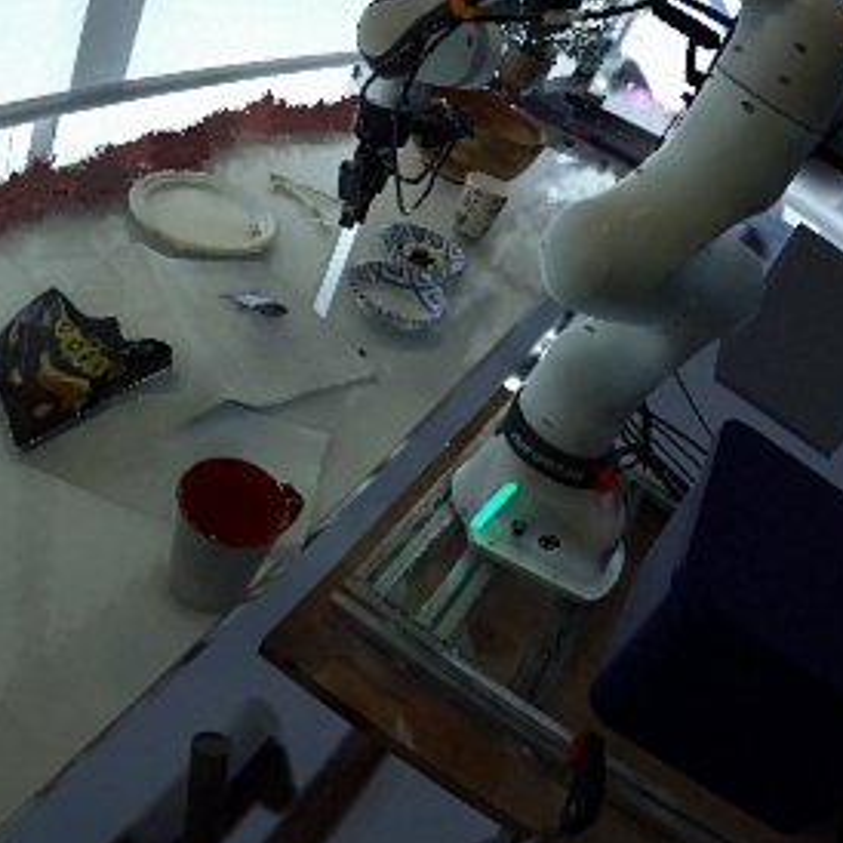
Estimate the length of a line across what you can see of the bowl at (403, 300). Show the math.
Real size ≈ 14.3 cm
Edges: (348, 273), (442, 320)
Size in the image = √((442 - 348)² + (320 - 273)²) = 105 px
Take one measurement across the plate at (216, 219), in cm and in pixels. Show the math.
Real size ≈ 22.3 cm
Edges: (129, 191), (279, 234)
Size in the image = √((279 - 129)² + (234 - 191)²) = 156 px
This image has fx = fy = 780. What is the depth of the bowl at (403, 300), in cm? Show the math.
Depth = focal length · real size / size in the image = 780 · 14.3 / 105 = 106.2 cm
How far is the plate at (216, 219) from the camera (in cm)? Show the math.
Depth = focal length · real size / size in the image = 780 · 22.3 / 156 = 111.5 cm
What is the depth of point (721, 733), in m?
0.66
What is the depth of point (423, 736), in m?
0.65
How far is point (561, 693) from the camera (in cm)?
74.6
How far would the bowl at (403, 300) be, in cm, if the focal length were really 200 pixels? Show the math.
Depth = focal length · real size / size in the image = 200 · 14.3 / 105 = 27.2 cm
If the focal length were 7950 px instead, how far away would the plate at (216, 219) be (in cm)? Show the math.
Depth = focal length · real size / size in the image = 7950 · 22.3 / 156 = 1136.4 cm
